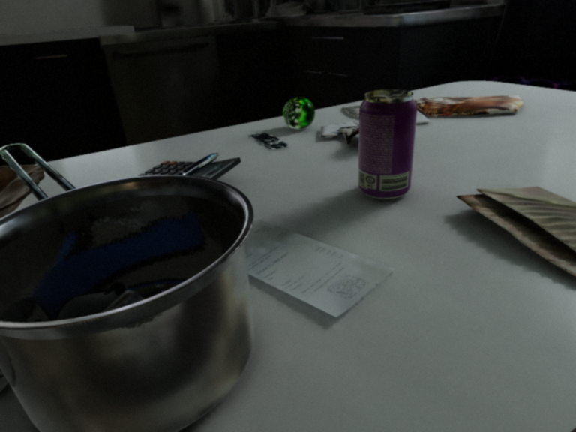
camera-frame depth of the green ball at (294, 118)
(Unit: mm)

777 mm

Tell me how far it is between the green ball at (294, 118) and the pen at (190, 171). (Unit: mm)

297 mm

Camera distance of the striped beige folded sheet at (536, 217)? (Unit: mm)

392 mm

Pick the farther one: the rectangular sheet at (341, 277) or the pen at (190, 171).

The pen

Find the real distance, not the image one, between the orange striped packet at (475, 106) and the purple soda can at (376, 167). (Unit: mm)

467 mm

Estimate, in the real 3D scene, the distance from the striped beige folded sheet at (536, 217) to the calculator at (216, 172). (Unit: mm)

372 mm

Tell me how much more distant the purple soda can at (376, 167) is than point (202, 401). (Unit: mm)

243 mm

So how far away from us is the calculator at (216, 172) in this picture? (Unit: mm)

538 mm

